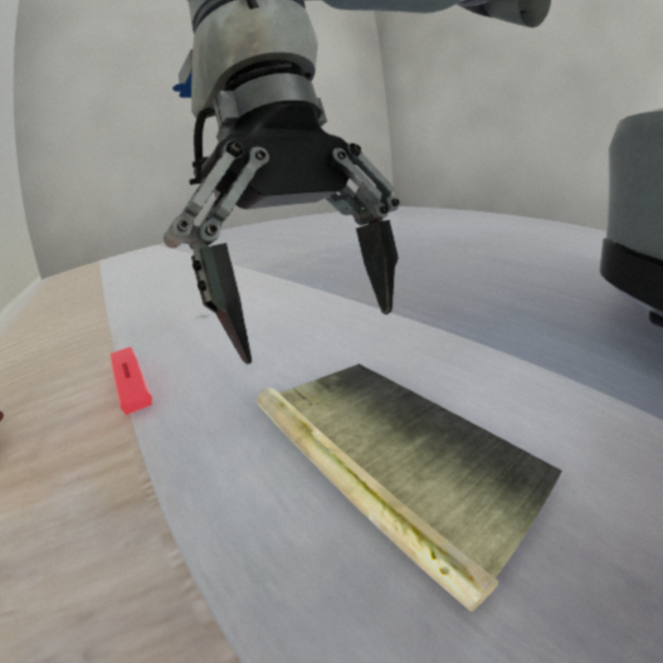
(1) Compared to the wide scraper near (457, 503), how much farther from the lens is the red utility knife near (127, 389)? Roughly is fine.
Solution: Around 11cm
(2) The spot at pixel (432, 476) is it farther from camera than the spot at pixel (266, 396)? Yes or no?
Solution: No
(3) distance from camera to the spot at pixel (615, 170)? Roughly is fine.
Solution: Around 27cm
